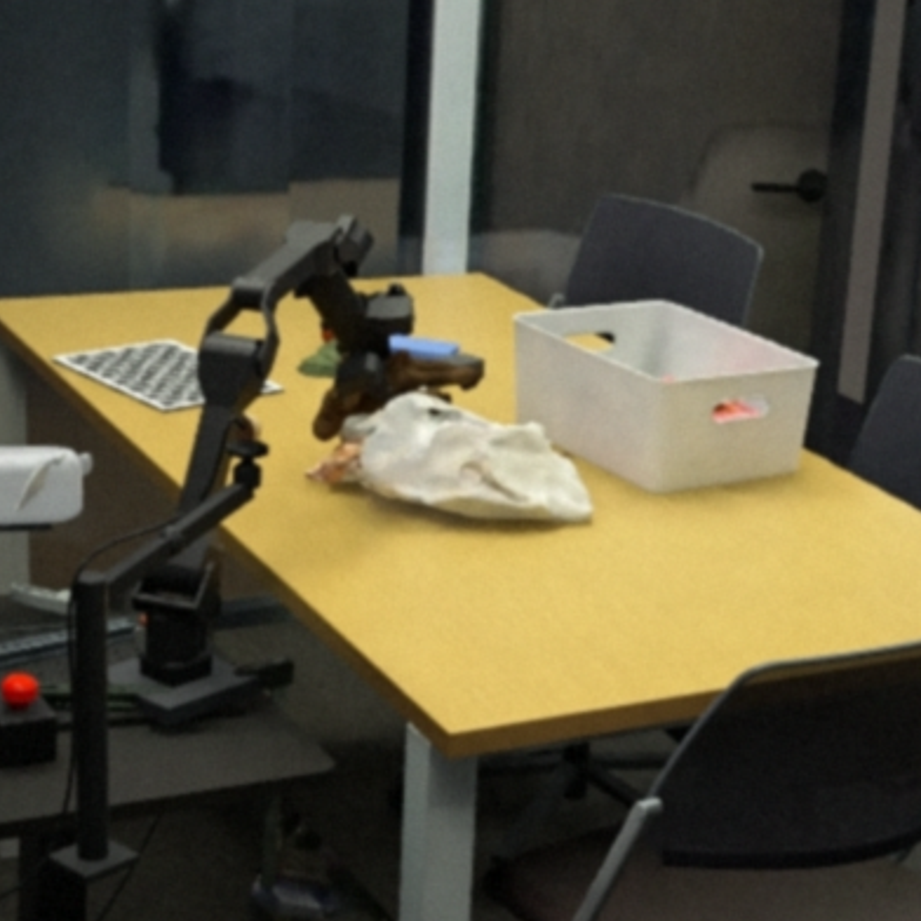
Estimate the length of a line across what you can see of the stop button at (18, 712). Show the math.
True size ≈ 10.1 cm
Opposite edges: (18, 674), (18, 765)
Size in the image = 765 − 674 = 91 px
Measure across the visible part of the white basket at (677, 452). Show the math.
True size ≈ 44.5 cm
Opposite edges: (514, 401), (810, 394)
Size in the image = √((810 − 514)² + (401 − 394)²) = 296 px
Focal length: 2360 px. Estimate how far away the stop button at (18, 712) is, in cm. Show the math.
Distance from the camera = focal length × true size / size in the image = 2360 × 10.1 / 91 = 261.9 cm
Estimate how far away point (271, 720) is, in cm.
280.2
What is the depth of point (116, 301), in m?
3.965
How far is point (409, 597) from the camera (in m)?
2.803
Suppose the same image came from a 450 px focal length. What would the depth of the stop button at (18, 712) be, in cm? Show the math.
Distance from the camera = focal length × true size / size in the image = 450 × 10.1 / 91 = 49.9 cm
